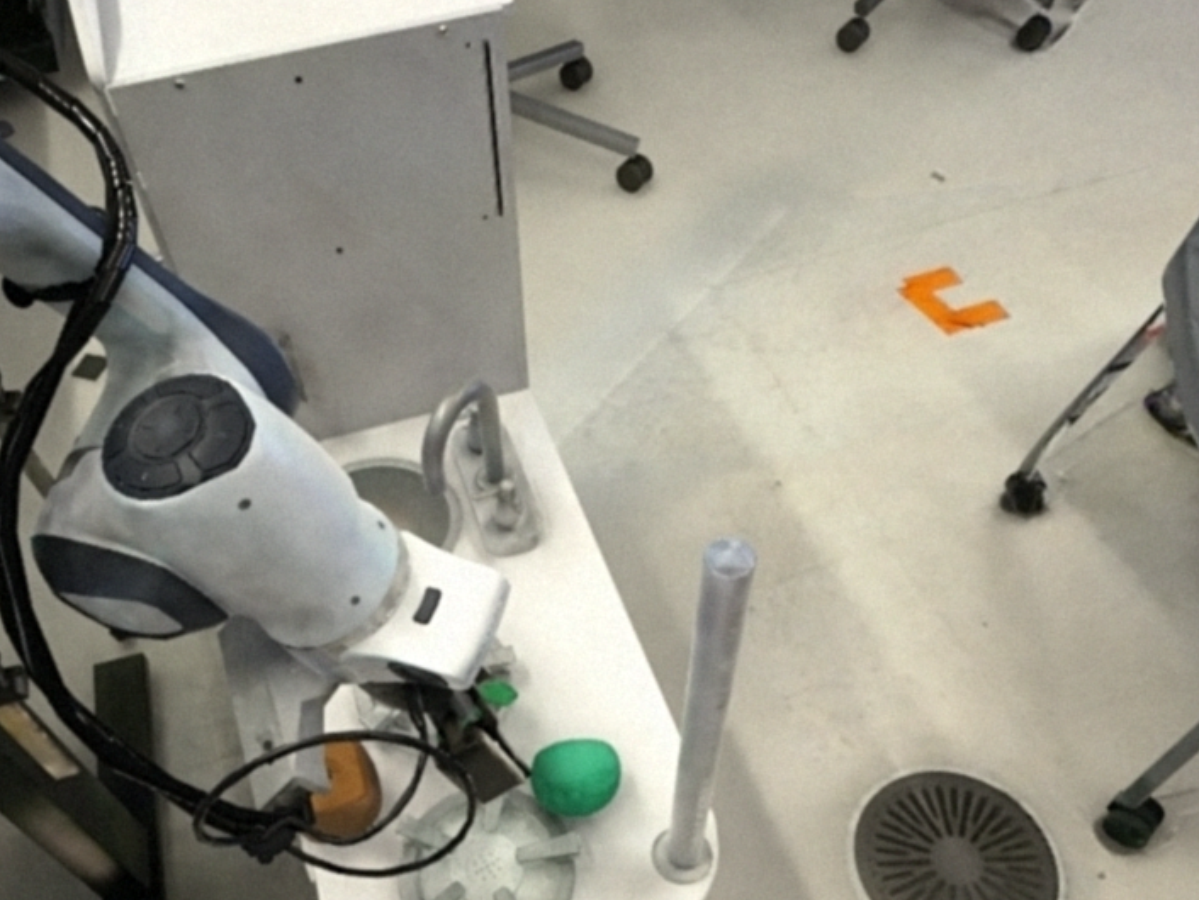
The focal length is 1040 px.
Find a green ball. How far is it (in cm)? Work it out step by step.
Position in the image: (593, 775)
Opposite edges: (574, 739), (574, 818)
Span in pixels = 818 - 739 = 79 px
Physical span: about 5.8 cm
Distance = focal length * physical span / span in pixels = 1040 * 5.8 / 79 = 76.4 cm
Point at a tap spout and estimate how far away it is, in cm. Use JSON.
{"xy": [491, 423], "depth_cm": 90.9}
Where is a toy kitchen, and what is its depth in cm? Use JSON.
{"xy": [94, 56], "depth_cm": 72.5}
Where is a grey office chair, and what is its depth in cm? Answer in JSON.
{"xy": [534, 111], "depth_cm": 195.9}
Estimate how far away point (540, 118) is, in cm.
196.4
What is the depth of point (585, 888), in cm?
76.9
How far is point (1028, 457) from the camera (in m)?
1.444
